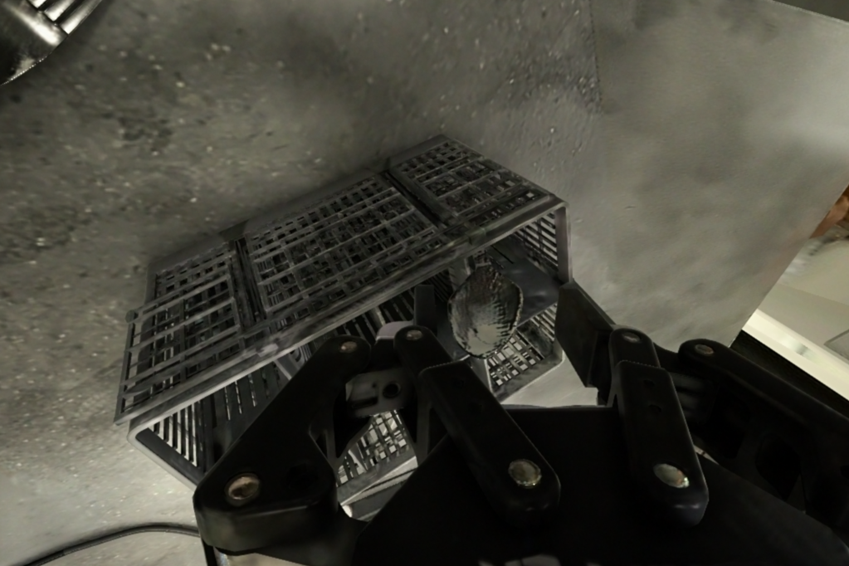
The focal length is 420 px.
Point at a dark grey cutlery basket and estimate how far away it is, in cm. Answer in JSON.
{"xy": [291, 325], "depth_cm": 17.9}
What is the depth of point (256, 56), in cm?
21.6
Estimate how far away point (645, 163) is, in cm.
42.4
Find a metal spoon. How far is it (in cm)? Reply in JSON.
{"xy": [479, 306], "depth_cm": 19.4}
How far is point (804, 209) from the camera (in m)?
0.704
